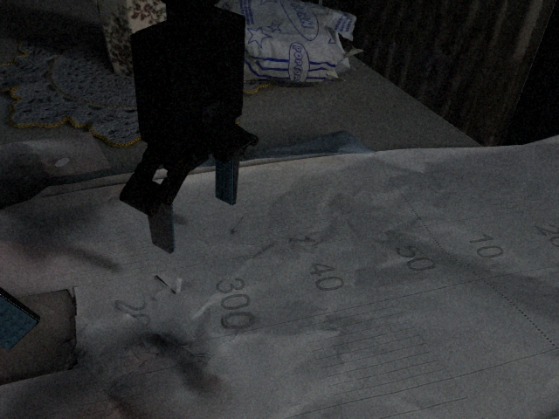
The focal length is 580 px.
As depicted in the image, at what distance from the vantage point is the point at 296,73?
3.114 feet

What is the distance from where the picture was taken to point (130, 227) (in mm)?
650

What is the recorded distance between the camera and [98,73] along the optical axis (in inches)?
37.54

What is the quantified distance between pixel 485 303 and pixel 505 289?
0.036 metres

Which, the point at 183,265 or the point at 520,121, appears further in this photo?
the point at 520,121

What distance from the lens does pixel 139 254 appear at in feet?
2.035

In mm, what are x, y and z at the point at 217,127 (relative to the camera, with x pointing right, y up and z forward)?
(-54, 70, 494)

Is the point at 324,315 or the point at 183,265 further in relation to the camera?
the point at 183,265

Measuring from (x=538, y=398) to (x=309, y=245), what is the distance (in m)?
0.273

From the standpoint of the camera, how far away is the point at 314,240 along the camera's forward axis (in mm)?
658

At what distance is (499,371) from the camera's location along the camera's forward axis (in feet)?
1.716

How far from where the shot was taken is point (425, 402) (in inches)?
19.45

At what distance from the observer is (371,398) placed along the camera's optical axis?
0.494m

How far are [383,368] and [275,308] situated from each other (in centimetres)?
12.0

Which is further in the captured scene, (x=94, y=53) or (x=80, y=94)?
(x=94, y=53)

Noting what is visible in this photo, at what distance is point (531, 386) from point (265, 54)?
0.627 m

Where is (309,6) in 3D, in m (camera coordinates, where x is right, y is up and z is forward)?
(0.050, 0.339, 0.964)
